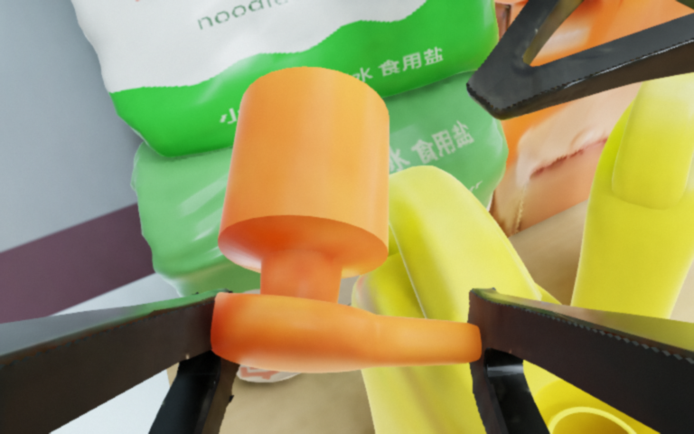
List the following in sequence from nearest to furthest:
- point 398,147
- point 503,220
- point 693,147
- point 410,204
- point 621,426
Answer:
point 621,426
point 410,204
point 693,147
point 398,147
point 503,220

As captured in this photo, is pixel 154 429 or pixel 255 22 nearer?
pixel 154 429

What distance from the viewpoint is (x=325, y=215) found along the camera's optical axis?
76mm

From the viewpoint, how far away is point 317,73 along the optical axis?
0.283 ft

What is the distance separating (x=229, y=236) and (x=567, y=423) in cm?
12.4

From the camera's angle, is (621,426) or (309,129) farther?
(621,426)

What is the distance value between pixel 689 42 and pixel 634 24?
392 millimetres

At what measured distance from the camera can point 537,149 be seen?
444 mm

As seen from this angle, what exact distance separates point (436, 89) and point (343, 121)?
259 mm

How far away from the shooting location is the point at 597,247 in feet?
0.96

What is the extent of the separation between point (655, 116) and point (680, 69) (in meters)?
0.15

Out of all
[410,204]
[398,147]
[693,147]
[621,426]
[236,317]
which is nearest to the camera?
[236,317]

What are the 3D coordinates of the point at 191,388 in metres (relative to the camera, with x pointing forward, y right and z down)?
(0.079, -0.027, 0.029)

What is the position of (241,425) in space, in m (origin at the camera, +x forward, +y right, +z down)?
(0.357, -0.082, 0.162)

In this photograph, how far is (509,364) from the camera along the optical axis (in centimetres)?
8.1

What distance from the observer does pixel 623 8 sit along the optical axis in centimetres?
40.3

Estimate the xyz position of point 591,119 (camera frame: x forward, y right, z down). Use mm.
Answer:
(460, 244, -97)

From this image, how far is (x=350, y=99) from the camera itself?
0.09 metres

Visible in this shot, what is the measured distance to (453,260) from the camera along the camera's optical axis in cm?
16.4

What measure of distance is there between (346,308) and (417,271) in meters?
0.10

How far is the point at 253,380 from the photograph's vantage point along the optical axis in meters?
0.38

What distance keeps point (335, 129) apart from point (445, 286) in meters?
0.10

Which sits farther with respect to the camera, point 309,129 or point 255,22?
point 255,22
